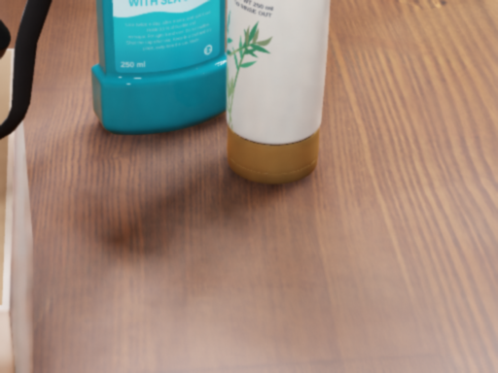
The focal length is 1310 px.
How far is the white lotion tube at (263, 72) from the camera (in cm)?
64.8
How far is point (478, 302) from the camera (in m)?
0.583
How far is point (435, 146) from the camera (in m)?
0.696
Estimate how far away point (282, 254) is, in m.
0.610
